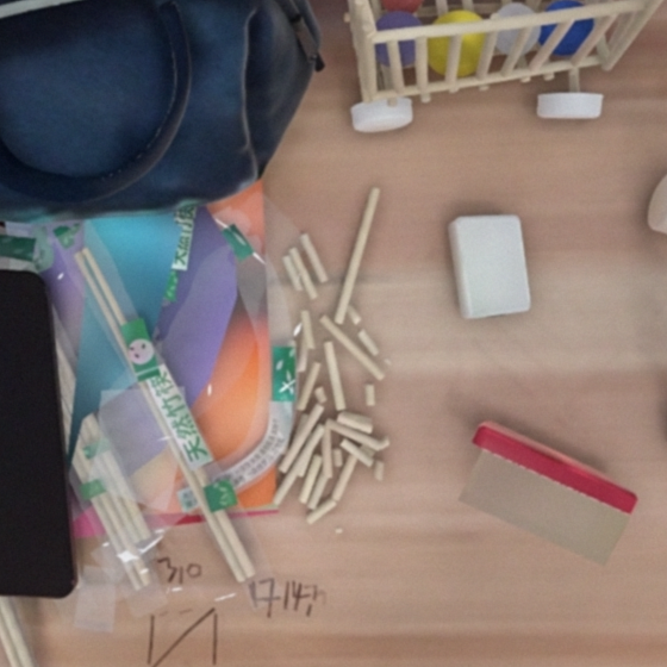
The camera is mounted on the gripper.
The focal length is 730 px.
the red-topped block measured length - 3 inches.
the red-topped block distance to camera - 14 inches.
